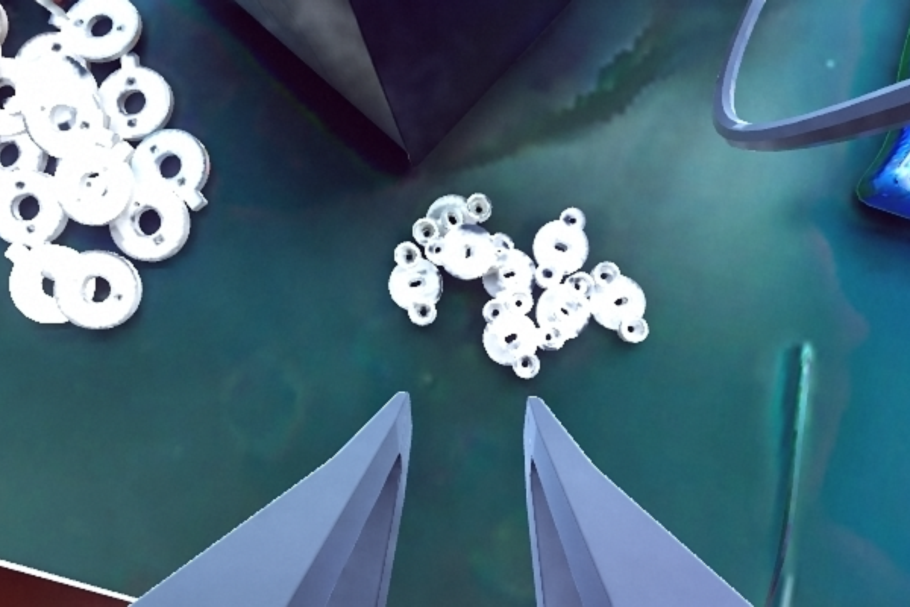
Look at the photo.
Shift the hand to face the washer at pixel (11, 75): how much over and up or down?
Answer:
left: 16.6 cm; up: 7.4 cm
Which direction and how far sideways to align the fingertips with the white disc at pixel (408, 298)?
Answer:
left: 2.2 cm
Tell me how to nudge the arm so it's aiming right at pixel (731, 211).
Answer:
right: 9.0 cm; up: 3.3 cm
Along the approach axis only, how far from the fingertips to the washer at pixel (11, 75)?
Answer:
about 8.5 cm
